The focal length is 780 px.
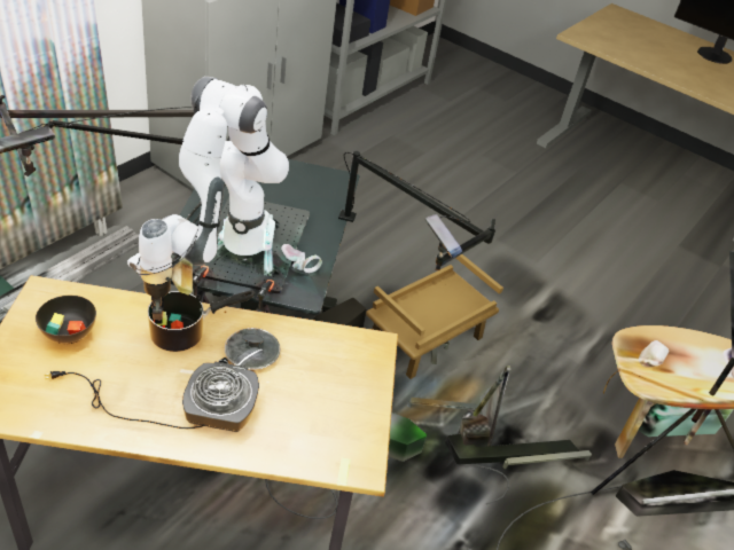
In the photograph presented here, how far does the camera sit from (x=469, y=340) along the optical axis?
11.842 feet

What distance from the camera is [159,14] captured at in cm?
360.3

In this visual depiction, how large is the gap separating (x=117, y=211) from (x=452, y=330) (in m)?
1.823

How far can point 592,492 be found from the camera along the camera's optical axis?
305.2 centimetres

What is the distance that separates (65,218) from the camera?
355.3 cm

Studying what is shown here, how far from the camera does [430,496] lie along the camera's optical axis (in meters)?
2.966

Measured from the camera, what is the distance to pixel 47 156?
3319mm

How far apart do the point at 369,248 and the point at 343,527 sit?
74.65 inches

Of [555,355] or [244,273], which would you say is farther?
[555,355]

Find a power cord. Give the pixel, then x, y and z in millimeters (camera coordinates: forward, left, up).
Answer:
(54, 376), at (2221, 888, -288)

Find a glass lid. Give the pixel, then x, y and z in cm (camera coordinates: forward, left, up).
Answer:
(256,347), at (238.2, 33.7, -22.2)

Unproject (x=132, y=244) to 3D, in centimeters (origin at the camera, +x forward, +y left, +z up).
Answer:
(374.0, 112.1, 14.5)

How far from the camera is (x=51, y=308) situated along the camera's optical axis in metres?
2.376

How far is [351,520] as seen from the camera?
284.6 cm

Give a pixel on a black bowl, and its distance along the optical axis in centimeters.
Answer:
[78, 305], 240.6 centimeters

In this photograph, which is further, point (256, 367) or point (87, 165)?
point (87, 165)

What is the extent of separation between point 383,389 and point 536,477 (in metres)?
1.058

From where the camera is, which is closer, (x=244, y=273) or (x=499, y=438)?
(x=244, y=273)

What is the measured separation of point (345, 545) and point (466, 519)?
46.9 centimetres

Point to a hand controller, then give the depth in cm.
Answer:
(299,257), 269.2 cm

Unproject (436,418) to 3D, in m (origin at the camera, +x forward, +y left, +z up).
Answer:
(3.246, -0.287, -0.596)

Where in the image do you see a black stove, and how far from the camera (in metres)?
(223, 386), 2.192 metres
